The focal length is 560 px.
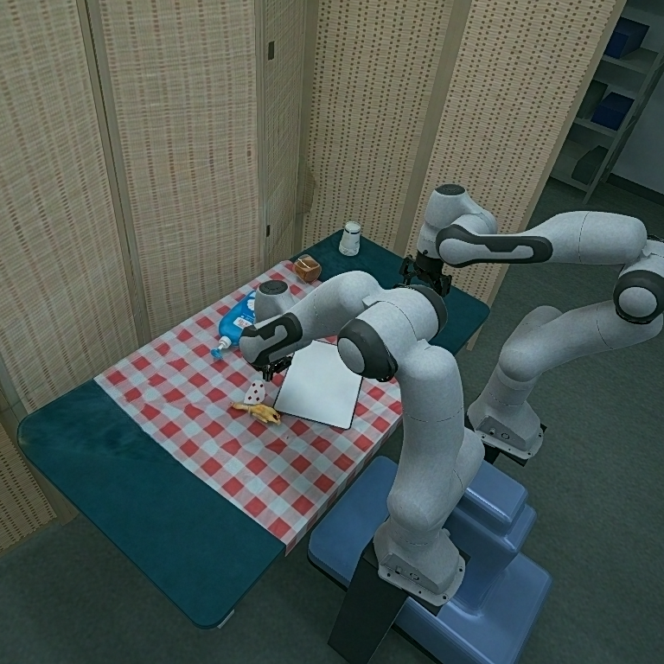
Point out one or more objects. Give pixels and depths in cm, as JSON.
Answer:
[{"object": "yellow rubber chicken", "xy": [266, 412], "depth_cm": 152.1}]

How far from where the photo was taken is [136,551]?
1.255 m

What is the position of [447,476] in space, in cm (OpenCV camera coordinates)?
(20.9, 26.2, 100.6)

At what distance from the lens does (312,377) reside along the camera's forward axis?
1665 millimetres

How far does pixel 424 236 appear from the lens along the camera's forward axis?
1.386 metres

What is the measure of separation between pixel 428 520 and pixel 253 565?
47.8 cm

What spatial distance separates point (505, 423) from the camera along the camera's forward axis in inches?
60.23

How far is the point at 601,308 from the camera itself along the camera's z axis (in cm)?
122.7

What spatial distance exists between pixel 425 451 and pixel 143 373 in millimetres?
944

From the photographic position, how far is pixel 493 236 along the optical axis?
121.1 centimetres

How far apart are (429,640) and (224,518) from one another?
32.83 inches

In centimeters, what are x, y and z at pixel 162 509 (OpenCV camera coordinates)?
(-40.5, 42.6, 133.0)

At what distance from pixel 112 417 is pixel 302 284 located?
0.780 metres

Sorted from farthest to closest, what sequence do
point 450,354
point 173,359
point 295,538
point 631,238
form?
point 173,359
point 295,538
point 631,238
point 450,354

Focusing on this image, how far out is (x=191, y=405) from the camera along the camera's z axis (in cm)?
154.7

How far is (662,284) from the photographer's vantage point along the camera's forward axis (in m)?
1.058

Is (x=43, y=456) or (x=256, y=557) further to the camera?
(x=43, y=456)

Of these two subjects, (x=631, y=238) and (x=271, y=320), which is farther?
(x=271, y=320)
